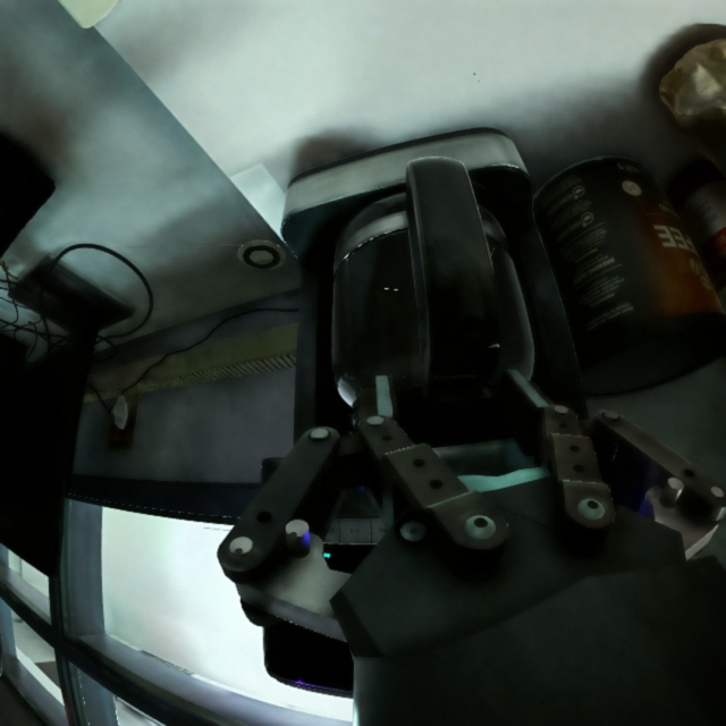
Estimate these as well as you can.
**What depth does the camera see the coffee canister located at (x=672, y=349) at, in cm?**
21.7 cm

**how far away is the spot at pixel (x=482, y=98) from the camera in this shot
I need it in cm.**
21.5 cm

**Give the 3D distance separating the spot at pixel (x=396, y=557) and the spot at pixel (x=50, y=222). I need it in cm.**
68.4 cm

